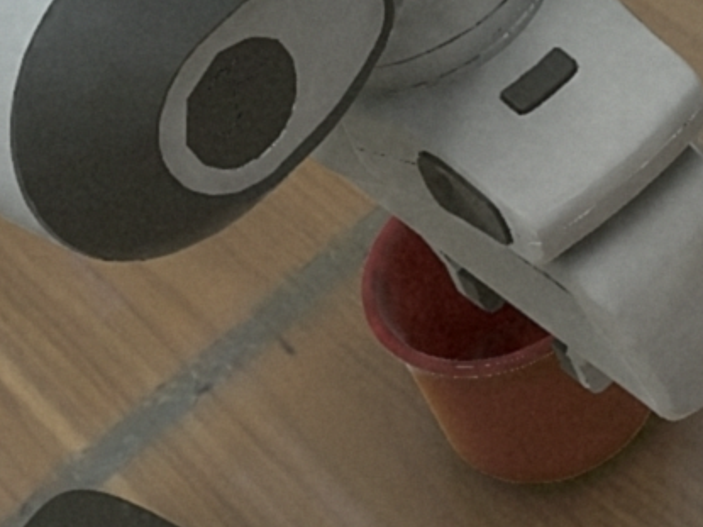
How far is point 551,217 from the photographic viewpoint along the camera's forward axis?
0.596 m

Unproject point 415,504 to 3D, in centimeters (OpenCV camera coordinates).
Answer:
(2.3, 8.5, 84.0)

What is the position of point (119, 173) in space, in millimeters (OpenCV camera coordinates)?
(-51, -20, 530)

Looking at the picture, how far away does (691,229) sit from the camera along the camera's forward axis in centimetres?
62.1

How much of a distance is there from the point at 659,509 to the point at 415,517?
8.9 cm

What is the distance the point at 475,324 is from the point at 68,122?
0.363 metres

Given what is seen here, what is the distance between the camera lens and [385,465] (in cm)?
85.5

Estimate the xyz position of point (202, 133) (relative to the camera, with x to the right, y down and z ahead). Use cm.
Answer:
(-3.3, -2.9, 53.5)

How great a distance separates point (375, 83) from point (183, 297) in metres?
0.338

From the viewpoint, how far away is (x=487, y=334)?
86.7cm

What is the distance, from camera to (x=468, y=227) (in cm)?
68.4

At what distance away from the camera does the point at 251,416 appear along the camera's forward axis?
89.0 centimetres

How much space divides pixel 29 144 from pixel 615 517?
34.4cm

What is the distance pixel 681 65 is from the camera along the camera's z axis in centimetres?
60.9

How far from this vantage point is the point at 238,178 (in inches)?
21.56

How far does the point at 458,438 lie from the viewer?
0.820 m

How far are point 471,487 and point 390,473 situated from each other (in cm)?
3.3
